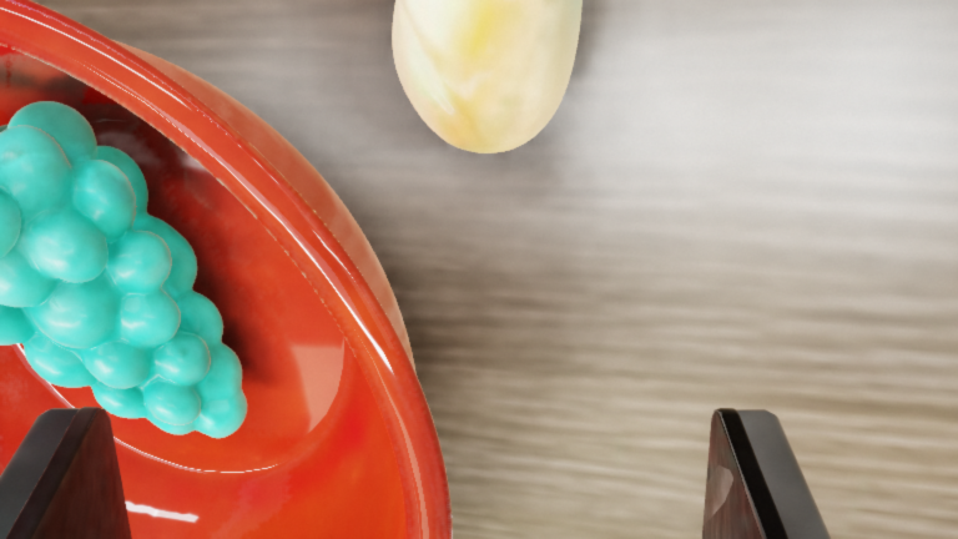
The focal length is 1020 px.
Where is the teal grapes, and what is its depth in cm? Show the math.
Pixel: (152, 359)
Endpoints: (17, 111), (148, 420)
Size in pixels = sqrt((148 - 17)^2 + (420 - 111)^2) = 336 px
Physical size ≈ 6.2 cm
Depth = focal length * physical size / size in pixels = 1020 * 6.2 / 336 = 18.8 cm
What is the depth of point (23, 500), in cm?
9.1
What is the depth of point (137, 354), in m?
0.190
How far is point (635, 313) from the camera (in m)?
0.188
